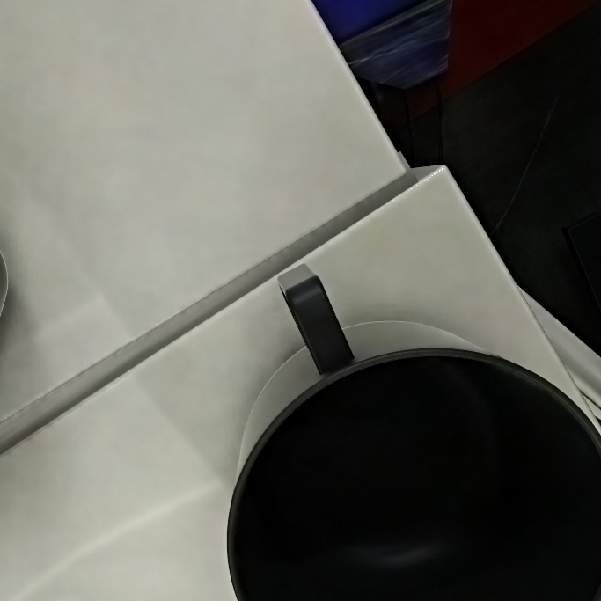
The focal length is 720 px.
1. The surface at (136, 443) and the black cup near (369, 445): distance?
101 mm
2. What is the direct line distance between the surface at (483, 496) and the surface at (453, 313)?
81 mm
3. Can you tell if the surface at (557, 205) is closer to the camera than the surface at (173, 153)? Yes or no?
no
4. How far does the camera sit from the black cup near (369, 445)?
314 mm
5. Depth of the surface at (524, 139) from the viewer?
1357 mm
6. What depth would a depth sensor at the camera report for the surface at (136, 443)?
309 mm
